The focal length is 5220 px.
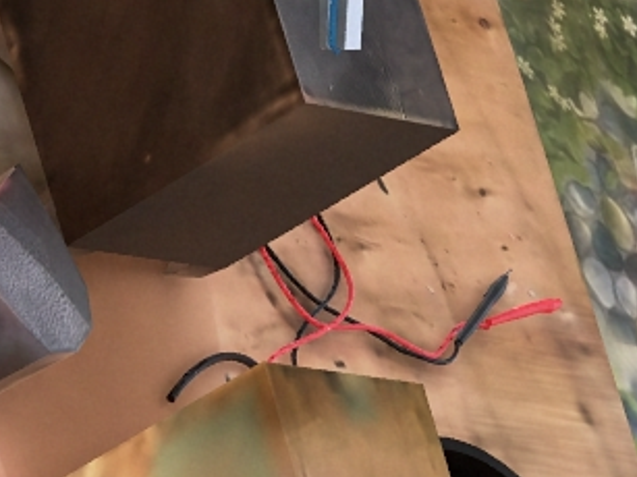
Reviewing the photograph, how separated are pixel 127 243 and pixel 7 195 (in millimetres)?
176

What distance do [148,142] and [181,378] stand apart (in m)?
0.19

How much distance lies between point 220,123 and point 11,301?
19.2 cm

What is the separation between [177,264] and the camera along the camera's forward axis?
3.34m

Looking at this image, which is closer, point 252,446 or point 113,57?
point 252,446

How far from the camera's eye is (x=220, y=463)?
3.03 m

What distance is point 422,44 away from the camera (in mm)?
3245

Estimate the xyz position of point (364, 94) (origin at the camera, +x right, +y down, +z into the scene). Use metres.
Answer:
(0.028, -0.088, 3.170)

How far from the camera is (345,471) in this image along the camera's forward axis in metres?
3.03

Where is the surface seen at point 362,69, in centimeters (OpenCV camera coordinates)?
(2.7, -10.3, 318.0)

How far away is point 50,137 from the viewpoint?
3.24 meters

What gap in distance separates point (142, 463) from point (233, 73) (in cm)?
25.3

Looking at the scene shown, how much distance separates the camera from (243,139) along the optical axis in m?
3.15

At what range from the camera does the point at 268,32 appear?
3.14 metres

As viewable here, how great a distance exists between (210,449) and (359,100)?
258 mm

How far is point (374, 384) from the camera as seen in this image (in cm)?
308.7

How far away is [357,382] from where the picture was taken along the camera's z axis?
3076mm

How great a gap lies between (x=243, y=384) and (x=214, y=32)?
0.26 m

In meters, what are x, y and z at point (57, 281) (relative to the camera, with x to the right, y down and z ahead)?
(-0.155, 0.025, 3.098)
